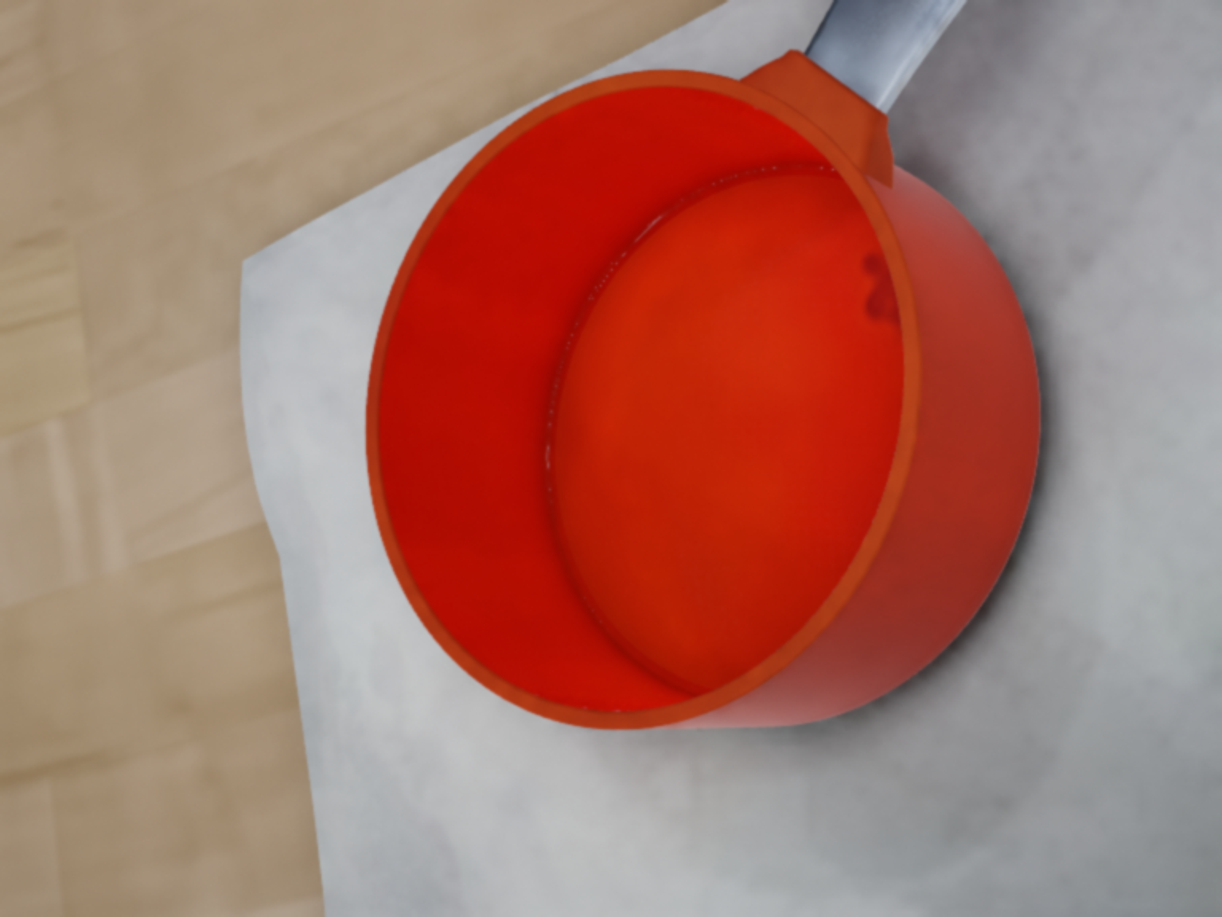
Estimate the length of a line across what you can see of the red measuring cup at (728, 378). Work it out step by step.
Actual size ≈ 7.8 cm
Edges: (366, 448), (1026, 322)
Size in pixels = √((1026 - 366)² + (448 - 322)²) = 672 px
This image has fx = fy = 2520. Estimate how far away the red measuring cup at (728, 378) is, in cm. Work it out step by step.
Distance from the camera = focal length × actual size / size in pixels = 2520 × 7.8 / 672 = 29.2 cm
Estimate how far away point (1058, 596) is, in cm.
28.3
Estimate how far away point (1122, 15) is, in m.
0.287
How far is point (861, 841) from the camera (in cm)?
29.3
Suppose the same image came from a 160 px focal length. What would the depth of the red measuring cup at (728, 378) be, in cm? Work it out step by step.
Distance from the camera = focal length × actual size / size in pixels = 160 × 7.8 / 672 = 1.9 cm
